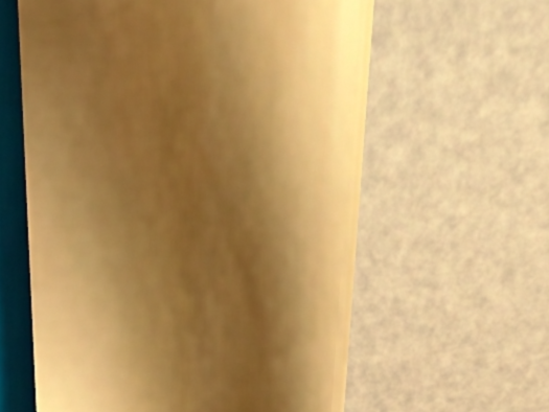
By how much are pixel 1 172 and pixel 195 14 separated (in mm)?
41

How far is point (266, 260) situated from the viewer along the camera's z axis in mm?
96

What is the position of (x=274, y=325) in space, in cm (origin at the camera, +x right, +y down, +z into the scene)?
(0.0, 1.2, 9.9)

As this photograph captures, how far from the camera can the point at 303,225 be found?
9.6 cm

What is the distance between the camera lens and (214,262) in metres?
0.095

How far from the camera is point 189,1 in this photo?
0.284 ft

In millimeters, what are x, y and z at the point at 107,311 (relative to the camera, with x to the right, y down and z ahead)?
(-16, 10, 94)

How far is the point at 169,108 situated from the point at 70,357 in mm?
27

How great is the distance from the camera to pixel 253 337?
99mm

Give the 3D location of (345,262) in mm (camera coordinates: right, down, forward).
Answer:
(7, 6, 99)

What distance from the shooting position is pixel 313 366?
10.1 cm

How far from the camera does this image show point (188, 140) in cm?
9.1

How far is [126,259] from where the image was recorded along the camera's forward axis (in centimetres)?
9.3

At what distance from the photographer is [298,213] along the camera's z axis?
95 mm
